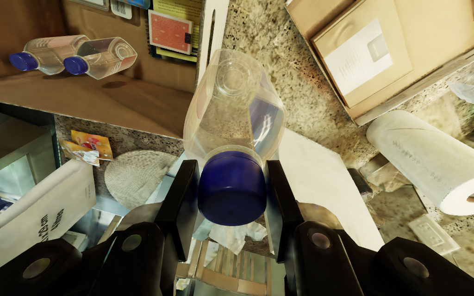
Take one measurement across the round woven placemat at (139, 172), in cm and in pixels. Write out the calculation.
True size ≈ 15.7 cm
Edge pixels: (117, 156), (157, 186)
Size in pixels = √((157 - 117)² + (186 - 156)²) = 50 px
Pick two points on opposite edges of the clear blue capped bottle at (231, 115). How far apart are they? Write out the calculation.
True size ≈ 5.6 cm
Edge pixels: (191, 99), (282, 136)
Size in pixels = √((282 - 191)² + (136 - 99)²) = 98 px
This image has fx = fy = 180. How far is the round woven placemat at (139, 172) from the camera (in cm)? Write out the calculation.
Distance from the camera = focal length · true size / size in pixels = 180 · 15.7 / 50 = 56.5 cm
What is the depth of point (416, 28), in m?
0.42
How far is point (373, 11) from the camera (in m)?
0.39
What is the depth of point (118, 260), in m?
0.04
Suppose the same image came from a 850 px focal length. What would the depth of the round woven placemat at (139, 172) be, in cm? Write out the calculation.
Distance from the camera = focal length · true size / size in pixels = 850 · 15.7 / 50 = 266.9 cm
